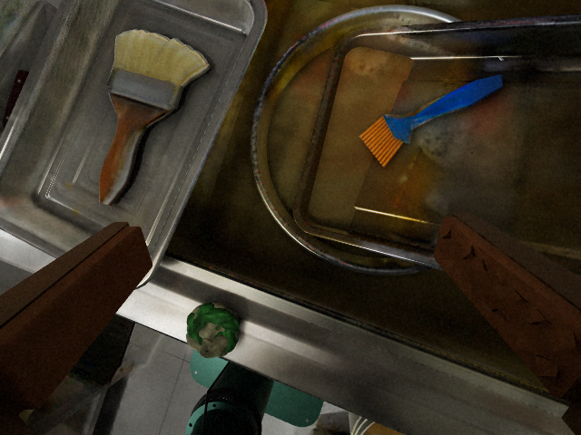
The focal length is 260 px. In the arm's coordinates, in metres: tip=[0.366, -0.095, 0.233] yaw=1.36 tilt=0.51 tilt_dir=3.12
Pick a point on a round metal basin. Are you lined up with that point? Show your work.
Round metal basin: at (389, 14)
Spot straight below the gripper: (315, 232)
Error right in the picture ≈ 0.109 m
Error up in the picture ≈ 0.286 m
Picture right, in the arm's axes = (cos(yaw), sin(yaw)) = (cos(1.36), sin(1.36)) = (0.209, 0.978)
Picture up, in the arm's axes = (-sin(yaw), cos(yaw)) = (-0.978, 0.209)
Move = error right × picture right + error up × picture up = 0.109 × (0.209, 0.978) + 0.286 × (-0.978, 0.209) = (-0.257, 0.166) m
Goal = tip + move = (0.366, -0.095) + (-0.257, 0.166) = (0.109, 0.071) m
Length of the move = √((-0.257)² + 0.166²) = 0.306 m
Lined up (within 0.02 m)? 0.306 ≥ 0.02, so no
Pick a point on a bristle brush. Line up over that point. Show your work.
Bristle brush: at (145, 74)
Spot straight below the gripper: (315, 232)
Error right in the picture ≈ -0.163 m
Error up in the picture ≈ 0.166 m
Picture right, in the arm's axes = (cos(yaw), sin(yaw)) = (cos(1.36), sin(1.36)) = (0.209, 0.978)
Picture up, in the arm's axes = (-sin(yaw), cos(yaw)) = (-0.978, 0.209)
Move = error right × picture right + error up × picture up = -0.163 × (0.209, 0.978) + 0.166 × (-0.978, 0.209) = (-0.196, -0.125) m
Goal = tip + move = (0.366, -0.095) + (-0.196, -0.125) = (0.170, -0.220) m
Length of the move = √((-0.196)² + (-0.125)²) = 0.232 m
Lined up before the move (within 0.02 m)? 0.232 ≥ 0.02, so no
